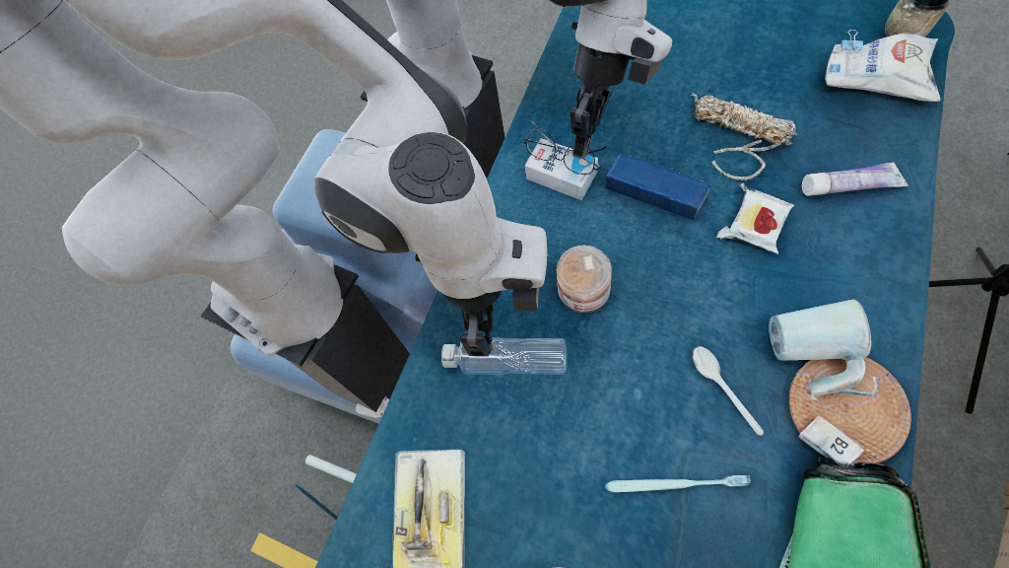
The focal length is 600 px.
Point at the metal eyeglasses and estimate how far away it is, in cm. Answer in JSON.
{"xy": [544, 145], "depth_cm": 97.0}
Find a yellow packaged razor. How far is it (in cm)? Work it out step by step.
Pixel: (440, 489)
Edge pixels: (393, 508), (464, 508)
Apparent size = 464 - 393 = 71 px
Real size: about 9.9 cm
Distance from the camera = focal length * real size / apparent size = 600 * 9.9 / 71 = 83.7 cm
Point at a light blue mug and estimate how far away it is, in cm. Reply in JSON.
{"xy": [815, 332], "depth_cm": 79.2}
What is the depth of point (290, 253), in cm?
82.1
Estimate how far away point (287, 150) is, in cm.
210.0
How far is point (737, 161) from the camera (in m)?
1.002
